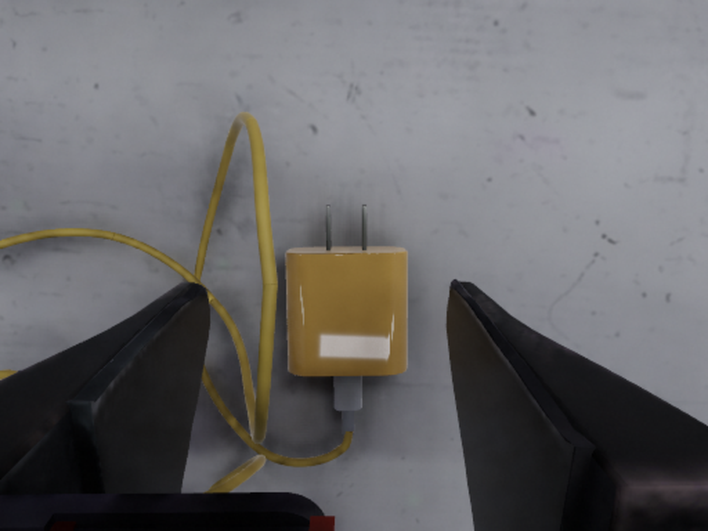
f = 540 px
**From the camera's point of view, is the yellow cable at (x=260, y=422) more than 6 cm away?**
yes

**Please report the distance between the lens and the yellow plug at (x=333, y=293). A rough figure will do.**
The camera is 18 cm from the yellow plug at (x=333, y=293).

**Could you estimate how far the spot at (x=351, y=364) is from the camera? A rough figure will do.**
18 cm, roughly.

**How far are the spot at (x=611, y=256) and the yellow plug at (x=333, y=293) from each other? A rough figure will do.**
Just about 11 cm.

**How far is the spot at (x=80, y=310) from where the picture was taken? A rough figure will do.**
About 21 cm.

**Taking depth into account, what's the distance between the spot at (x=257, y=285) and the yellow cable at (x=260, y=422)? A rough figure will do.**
Somewhere around 9 cm.

